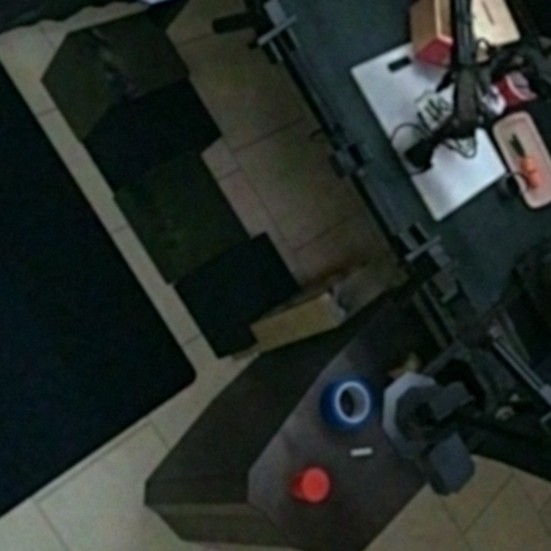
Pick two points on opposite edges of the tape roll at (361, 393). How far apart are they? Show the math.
Actual size ~ 10.9 cm
Edges: (320, 410), (371, 397)
Apparent size = sqrt((371 - 320)**2 + (410 - 397)**2) = 53 px
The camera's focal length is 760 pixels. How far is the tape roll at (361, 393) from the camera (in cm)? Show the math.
Depth = focal length * actual size / apparent size = 760 * 10.9 / 53 = 156.3 cm
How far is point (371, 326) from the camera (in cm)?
169.5
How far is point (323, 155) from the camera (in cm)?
245.8
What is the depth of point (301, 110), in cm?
244.9
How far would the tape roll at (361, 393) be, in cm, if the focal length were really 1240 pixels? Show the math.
Depth = focal length * actual size / apparent size = 1240 * 10.9 / 53 = 255.0 cm
